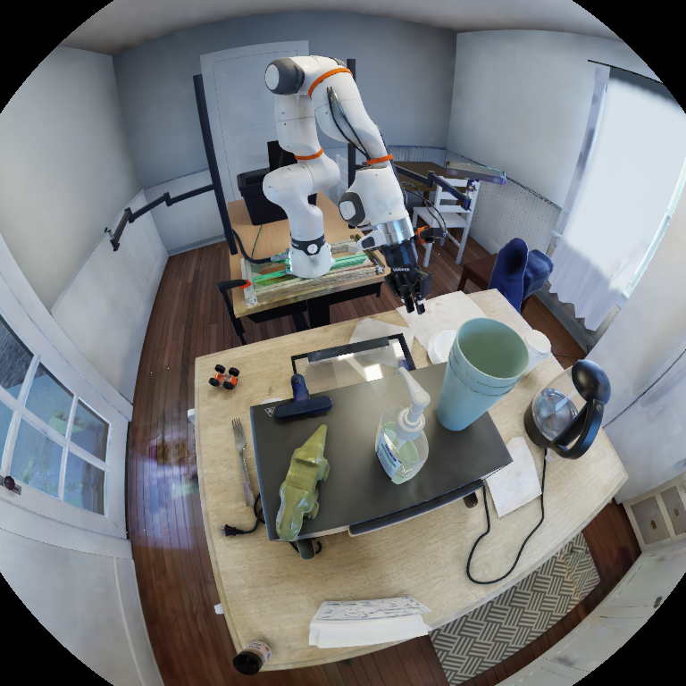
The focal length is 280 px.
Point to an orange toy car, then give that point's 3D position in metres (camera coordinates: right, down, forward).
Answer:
(215, 382), at (-0.305, 0.095, 0.630)

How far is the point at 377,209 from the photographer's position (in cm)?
54.4

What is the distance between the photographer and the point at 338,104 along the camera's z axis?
434 millimetres

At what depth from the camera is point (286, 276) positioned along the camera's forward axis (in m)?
0.990

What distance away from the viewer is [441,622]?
0.323m

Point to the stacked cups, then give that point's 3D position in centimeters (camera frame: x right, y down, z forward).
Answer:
(455, 395), at (13.1, 6.1, 30.9)

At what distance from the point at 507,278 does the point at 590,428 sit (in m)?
1.028

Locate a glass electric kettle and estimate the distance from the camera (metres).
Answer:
(561,422), 0.455 metres

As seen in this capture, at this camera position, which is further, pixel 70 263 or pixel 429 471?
pixel 70 263

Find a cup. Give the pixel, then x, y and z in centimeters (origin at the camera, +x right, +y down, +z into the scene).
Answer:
(460, 371), at (12.3, 3.0, 28.1)

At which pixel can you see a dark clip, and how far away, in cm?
[299, 407], 39.7 cm

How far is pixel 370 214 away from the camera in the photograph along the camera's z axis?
0.572m

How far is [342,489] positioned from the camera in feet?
1.094

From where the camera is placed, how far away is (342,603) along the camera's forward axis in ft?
1.162

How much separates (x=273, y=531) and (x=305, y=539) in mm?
151

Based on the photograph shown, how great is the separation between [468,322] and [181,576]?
5.573 feet

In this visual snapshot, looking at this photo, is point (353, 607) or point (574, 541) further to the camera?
point (574, 541)

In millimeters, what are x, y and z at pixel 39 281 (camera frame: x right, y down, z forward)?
(-1555, -314, 831)

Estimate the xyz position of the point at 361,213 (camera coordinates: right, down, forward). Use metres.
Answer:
(0.040, -0.285, 0.582)

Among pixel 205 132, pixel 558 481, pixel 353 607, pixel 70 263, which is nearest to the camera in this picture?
pixel 353 607

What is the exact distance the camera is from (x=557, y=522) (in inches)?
16.31

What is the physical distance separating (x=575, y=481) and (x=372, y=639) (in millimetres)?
586
